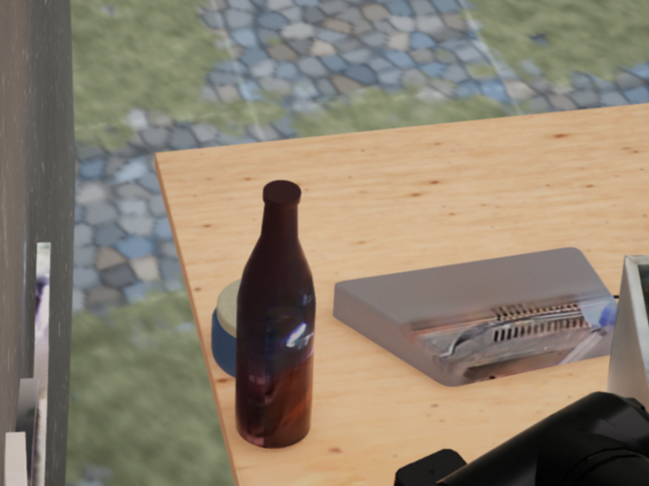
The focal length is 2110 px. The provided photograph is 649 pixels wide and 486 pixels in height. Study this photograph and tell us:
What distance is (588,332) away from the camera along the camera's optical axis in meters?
1.74

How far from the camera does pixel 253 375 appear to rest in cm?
161.3

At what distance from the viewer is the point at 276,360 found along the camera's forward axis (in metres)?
1.60

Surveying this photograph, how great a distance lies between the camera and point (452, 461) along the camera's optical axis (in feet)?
4.31

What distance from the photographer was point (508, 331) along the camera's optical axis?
1.73 metres

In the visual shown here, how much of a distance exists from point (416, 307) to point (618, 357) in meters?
0.24

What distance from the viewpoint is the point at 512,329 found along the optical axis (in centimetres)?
173.3

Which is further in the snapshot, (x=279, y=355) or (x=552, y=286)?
(x=552, y=286)

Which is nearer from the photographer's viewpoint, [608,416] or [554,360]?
[608,416]

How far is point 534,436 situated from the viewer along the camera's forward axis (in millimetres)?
1123

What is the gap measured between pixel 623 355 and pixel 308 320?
23.7cm

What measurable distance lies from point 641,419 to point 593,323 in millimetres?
627

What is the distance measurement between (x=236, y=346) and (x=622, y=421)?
1.825 ft

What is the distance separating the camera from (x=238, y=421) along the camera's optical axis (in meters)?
1.66

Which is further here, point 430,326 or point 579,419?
point 430,326

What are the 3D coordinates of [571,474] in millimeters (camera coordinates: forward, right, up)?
(1083, 127, -119)

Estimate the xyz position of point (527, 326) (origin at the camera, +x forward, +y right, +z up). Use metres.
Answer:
(1.737, 0.167, -0.068)

